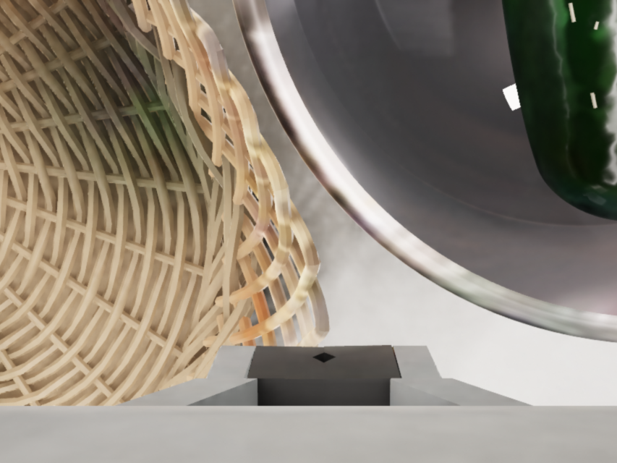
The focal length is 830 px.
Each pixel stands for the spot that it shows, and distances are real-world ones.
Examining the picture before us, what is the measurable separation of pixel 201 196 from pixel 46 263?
52 millimetres

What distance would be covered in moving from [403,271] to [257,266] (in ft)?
0.16

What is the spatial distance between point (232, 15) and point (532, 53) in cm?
9.1

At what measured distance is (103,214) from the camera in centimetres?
24.9

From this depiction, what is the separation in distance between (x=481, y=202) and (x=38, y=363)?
147 mm

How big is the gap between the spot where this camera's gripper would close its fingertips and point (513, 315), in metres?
0.05

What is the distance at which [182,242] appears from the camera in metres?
0.24

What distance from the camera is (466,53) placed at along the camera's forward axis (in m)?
0.23

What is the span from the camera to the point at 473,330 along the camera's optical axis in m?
0.26

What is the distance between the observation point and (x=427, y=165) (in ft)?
0.74

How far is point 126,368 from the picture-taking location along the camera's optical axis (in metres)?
0.27

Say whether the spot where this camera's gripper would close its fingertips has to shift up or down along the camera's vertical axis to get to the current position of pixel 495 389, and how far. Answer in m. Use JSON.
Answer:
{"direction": "down", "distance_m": 0.027}

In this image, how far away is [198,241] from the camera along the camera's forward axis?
247 millimetres

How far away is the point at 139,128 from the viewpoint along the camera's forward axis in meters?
0.24

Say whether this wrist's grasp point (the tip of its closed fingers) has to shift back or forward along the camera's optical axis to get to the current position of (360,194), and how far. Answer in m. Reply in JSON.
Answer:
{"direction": "forward", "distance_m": 0.033}

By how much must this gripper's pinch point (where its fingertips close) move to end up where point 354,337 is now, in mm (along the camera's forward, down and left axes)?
(140, 10, -12)

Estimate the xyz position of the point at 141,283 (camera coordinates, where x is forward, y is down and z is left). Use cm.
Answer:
(25.1, 1.6, 5.1)

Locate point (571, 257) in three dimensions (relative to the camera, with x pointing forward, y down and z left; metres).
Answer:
(0.193, 0.006, -0.062)

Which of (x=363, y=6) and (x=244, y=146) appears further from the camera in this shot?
(x=363, y=6)

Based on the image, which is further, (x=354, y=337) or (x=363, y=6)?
(x=354, y=337)

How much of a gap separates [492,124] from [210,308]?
10.1cm

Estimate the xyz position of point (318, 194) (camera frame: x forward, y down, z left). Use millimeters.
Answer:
(247, -11, -3)

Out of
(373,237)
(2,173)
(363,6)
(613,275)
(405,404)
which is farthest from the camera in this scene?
(2,173)

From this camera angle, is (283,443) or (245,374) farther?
(245,374)

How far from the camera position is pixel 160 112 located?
0.24m

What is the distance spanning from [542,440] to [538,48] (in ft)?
0.44

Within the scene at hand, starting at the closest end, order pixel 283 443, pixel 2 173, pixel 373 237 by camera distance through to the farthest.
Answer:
pixel 283 443
pixel 373 237
pixel 2 173
